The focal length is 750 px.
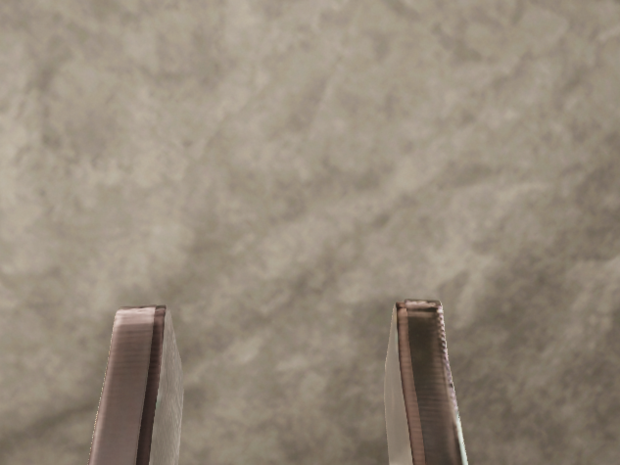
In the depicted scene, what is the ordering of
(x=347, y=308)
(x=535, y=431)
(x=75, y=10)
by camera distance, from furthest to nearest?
(x=535, y=431) > (x=347, y=308) > (x=75, y=10)

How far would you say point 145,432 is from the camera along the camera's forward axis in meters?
0.091

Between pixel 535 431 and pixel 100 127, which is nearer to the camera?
pixel 100 127

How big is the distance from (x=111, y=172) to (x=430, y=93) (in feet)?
0.286

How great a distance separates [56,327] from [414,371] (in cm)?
12.9

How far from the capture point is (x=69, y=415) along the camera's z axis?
202 mm

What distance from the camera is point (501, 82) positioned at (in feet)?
0.659

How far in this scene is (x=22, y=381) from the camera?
199 millimetres

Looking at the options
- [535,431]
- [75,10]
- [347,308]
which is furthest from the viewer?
[535,431]

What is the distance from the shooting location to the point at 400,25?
0.648 feet

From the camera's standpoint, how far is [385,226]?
8.10 inches

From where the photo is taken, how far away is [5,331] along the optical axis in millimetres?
197

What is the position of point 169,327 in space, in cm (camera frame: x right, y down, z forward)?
(-2.0, 1.4, 10.7)

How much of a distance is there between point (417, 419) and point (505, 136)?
0.127 meters

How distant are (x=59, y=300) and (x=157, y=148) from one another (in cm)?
4.8

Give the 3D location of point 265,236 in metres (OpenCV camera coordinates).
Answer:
(-0.012, 0.001, 0.203)

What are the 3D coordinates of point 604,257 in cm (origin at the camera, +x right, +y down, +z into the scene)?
(8.7, 0.7, 22.0)

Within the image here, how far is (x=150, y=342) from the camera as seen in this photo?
0.325ft

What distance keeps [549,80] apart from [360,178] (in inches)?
2.30

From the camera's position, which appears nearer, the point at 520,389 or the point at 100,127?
the point at 100,127

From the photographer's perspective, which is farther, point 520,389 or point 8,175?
point 520,389

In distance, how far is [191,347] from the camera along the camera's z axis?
0.674 feet

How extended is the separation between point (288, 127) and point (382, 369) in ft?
0.245
